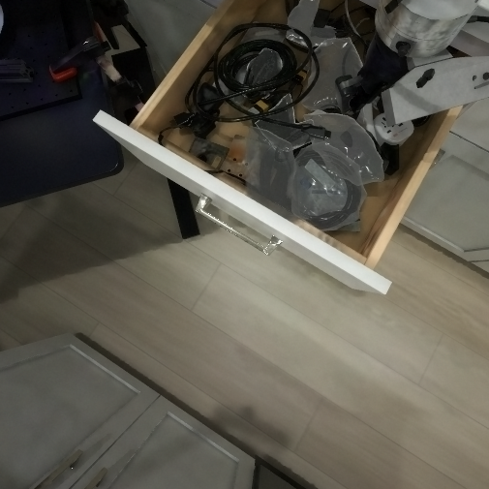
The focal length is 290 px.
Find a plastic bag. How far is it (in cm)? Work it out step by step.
Position in the image: (261, 155)
Endpoints: (245, 180), (296, 168)
Apparent size = √((296 − 245)² + (180 − 168)²) = 52 px
Physical size ≈ 7.3 cm
Depth = focal length × physical size / apparent size = 290 × 7.3 / 52 = 40.7 cm
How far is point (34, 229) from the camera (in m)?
1.261
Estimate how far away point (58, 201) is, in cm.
128.2
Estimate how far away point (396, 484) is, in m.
1.095
